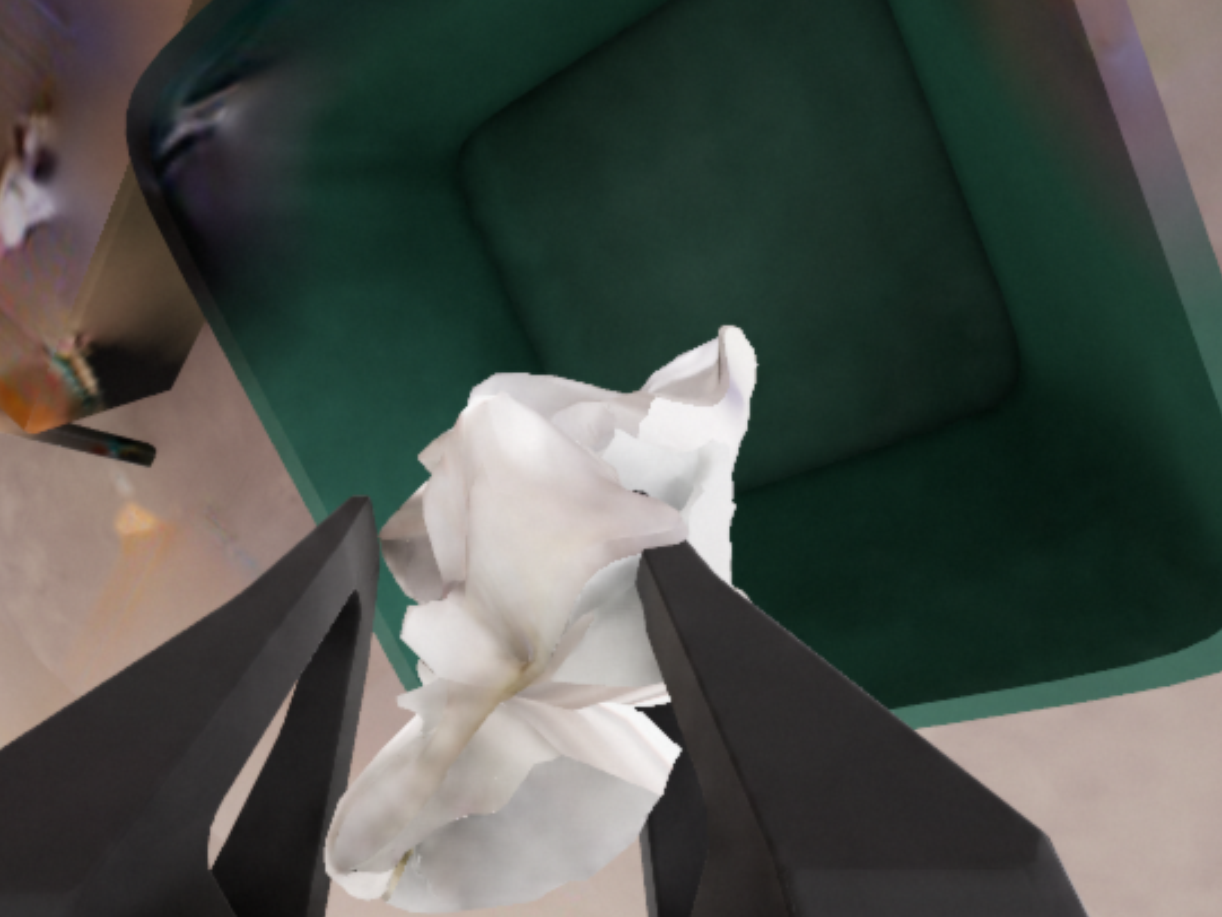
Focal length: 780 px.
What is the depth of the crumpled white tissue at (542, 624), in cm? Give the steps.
True size ≈ 7.3 cm
Edge pixels: (494, 907), (584, 384)
Size in pixels = √((584 - 494)² + (907 - 384)²) = 531 px
Depth = focal length · true size / size in pixels = 780 · 7.3 / 531 = 10.7 cm
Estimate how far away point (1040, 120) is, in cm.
25.3
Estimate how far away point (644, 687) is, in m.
0.09
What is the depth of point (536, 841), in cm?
9.8
